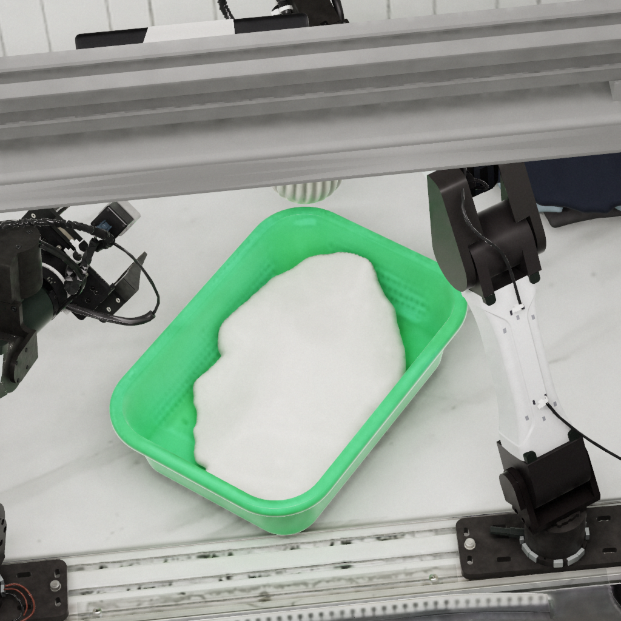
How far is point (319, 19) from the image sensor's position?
2.440 meters

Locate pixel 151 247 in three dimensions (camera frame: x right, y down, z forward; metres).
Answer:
(-0.184, -0.073, 2.771)

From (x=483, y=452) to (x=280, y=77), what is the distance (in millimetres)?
1079

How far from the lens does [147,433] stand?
8.463ft

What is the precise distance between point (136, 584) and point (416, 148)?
102.3cm

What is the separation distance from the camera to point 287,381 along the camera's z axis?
256.7 centimetres

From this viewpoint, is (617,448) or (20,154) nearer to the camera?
(20,154)

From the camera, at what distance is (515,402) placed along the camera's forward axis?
92.32 inches

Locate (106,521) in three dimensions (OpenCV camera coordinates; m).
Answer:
(-0.217, 0.224, 2.534)

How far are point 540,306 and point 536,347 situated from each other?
36.2 centimetres

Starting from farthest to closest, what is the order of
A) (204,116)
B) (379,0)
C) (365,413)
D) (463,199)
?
(379,0) → (365,413) → (463,199) → (204,116)

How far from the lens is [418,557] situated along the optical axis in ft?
8.199

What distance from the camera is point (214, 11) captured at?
293.7cm

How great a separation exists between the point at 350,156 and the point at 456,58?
9.9 cm

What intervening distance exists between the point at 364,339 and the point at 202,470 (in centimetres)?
26.8

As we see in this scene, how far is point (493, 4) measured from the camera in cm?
296.9

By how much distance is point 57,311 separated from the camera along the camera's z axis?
2.438 m

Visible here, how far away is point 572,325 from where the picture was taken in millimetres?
2666

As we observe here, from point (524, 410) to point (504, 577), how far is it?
216 millimetres

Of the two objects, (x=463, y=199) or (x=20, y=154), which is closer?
(x=20, y=154)

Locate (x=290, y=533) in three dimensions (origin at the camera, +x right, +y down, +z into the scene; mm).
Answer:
(-21, 233, 2498)

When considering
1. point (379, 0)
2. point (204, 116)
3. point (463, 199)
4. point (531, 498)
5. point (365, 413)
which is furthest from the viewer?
point (379, 0)

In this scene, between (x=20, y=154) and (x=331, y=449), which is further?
(x=331, y=449)
